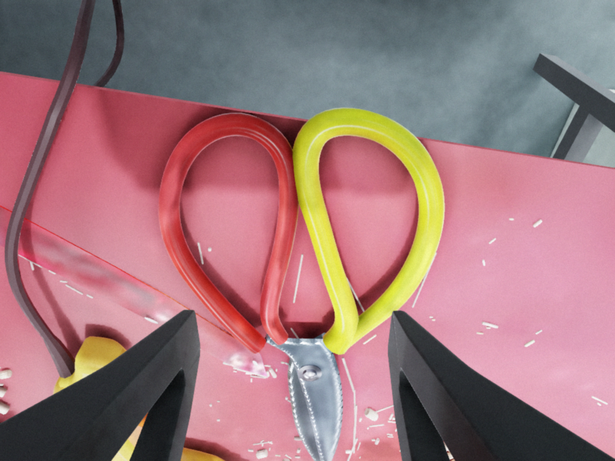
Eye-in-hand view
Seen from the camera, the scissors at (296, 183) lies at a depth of 157 millimetres.
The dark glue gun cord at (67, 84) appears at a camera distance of 140 millimetres.
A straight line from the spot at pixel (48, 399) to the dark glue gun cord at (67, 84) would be 105 millimetres long.
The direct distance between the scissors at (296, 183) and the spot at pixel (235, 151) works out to 25 millimetres.
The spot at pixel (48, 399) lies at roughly 69 millimetres from the camera.
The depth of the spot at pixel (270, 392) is 243 millimetres.
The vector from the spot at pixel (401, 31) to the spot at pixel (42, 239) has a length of 765 millimetres.
